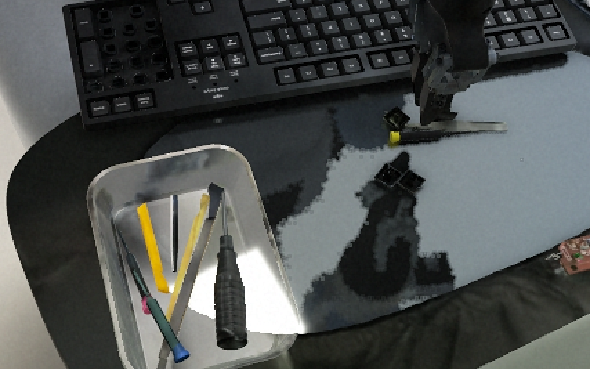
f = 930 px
From the viewpoint of this photo, the blue capped mini screwdriver near (x=159, y=317) is 640 mm away.
In this image, the depth of the point at (x=69, y=238) is roughly 689 mm.
The camera is separated from the clear plastic tub near (x=270, y=326) by 658 mm.
